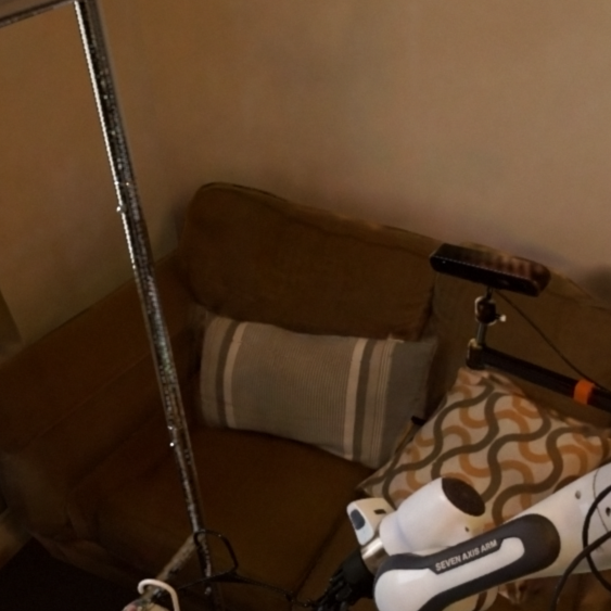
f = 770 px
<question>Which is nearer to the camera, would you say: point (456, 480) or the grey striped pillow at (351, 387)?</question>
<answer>Point (456, 480)</answer>
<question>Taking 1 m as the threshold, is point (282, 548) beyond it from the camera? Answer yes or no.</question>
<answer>Yes</answer>
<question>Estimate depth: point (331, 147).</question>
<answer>2.30 m</answer>
